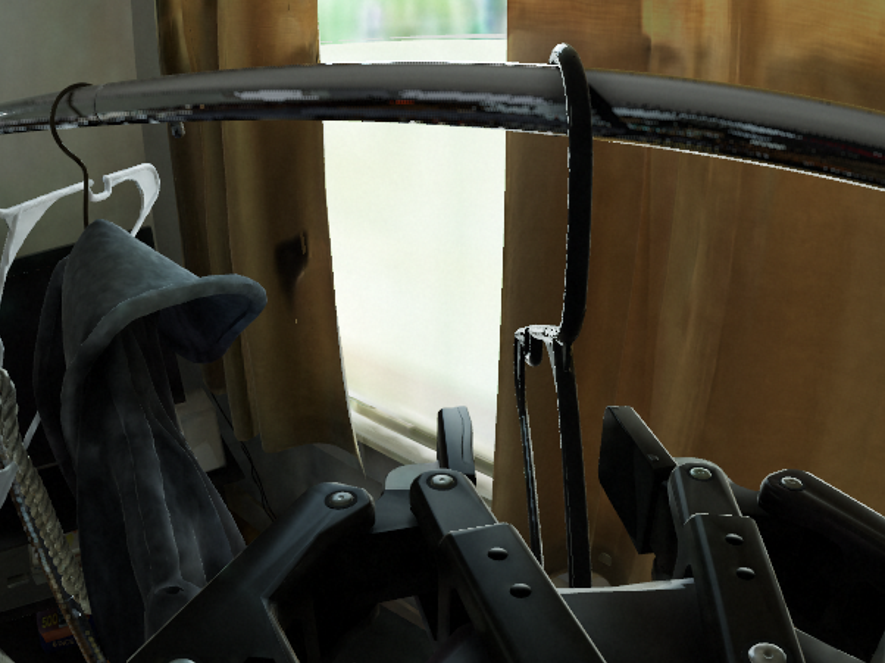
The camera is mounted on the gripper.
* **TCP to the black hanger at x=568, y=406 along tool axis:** 37 mm.
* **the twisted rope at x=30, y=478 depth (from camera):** 456 mm.
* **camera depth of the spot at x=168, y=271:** 323 mm.
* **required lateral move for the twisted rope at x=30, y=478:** Left.
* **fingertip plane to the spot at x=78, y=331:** 123 mm.
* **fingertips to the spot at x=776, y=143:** 105 mm.
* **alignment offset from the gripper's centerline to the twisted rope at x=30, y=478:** Left by 334 mm, then down by 158 mm.
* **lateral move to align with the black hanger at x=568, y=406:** Right by 17 mm.
